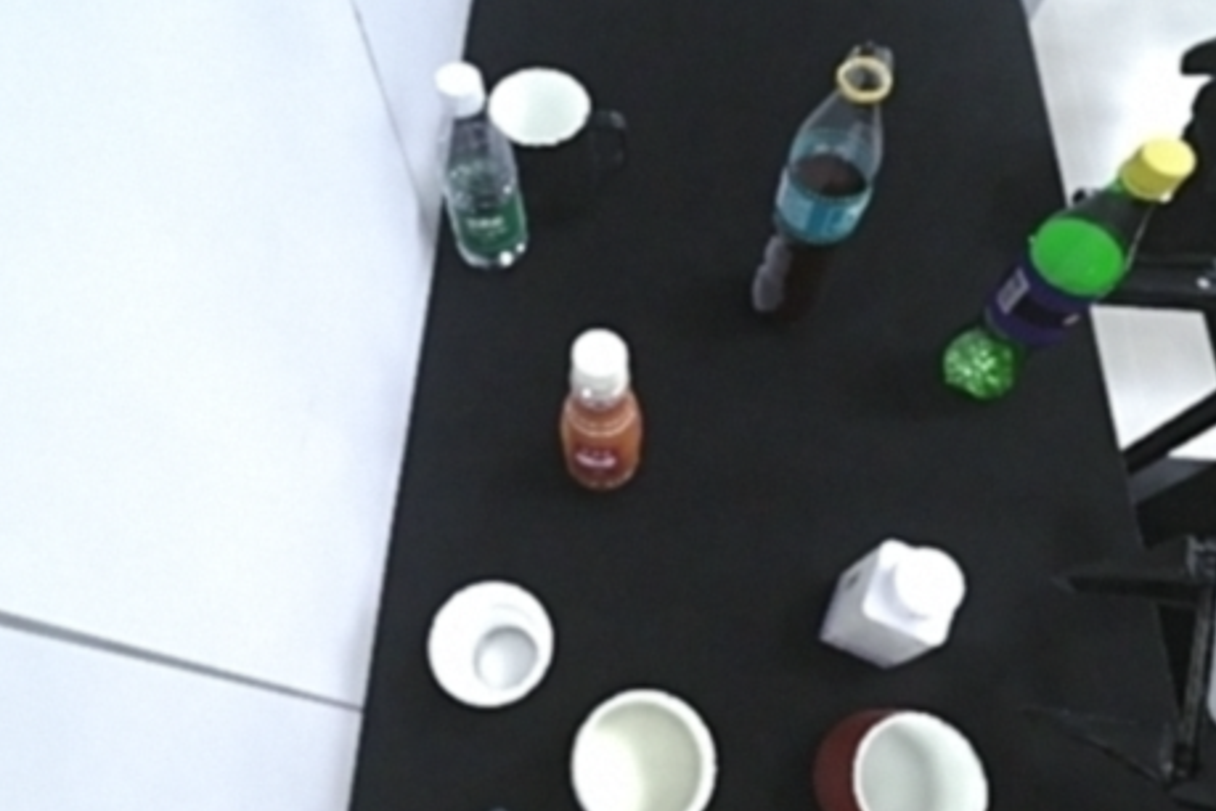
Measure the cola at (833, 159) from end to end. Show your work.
Real span ~ 22.5 cm
Opposite edges: (779, 325), (872, 45)
Apparent span = sqrt((872 - 779)**2 + (325 - 45)**2) = 295 px
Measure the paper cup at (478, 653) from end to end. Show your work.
Real span ~ 7.5 cm
Opposite edges: (445, 687), (532, 600)
Apparent span = sqrt((532 - 445)**2 + (687 - 600)**2) = 123 px
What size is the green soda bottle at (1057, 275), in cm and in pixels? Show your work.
Real span ~ 22.9 cm
Opposite edges: (948, 385), (1186, 147)
Apparent span = sqrt((1186 - 948)**2 + (385 - 147)**2) = 337 px
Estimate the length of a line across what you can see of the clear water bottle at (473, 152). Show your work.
Real span ~ 16.9 cm
Opposite edges: (456, 64), (497, 270)
Apparent span = sqrt((497 - 456)**2 + (270 - 64)**2) = 210 px
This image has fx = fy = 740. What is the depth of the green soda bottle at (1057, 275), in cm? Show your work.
Distance = focal length * real span / apparent span = 740 * 22.9 / 337 = 50.3 cm
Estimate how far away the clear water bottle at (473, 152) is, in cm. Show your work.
Distance = focal length * real span / apparent span = 740 * 16.9 / 210 = 59.6 cm
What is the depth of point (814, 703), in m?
0.54
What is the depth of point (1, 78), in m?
0.21
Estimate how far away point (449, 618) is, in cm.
47.7
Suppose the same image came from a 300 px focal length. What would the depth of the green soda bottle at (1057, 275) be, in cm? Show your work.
Distance = focal length * real span / apparent span = 300 * 22.9 / 337 = 20.4 cm
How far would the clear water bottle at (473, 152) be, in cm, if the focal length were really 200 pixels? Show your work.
Distance = focal length * real span / apparent span = 200 * 16.9 / 210 = 16.1 cm
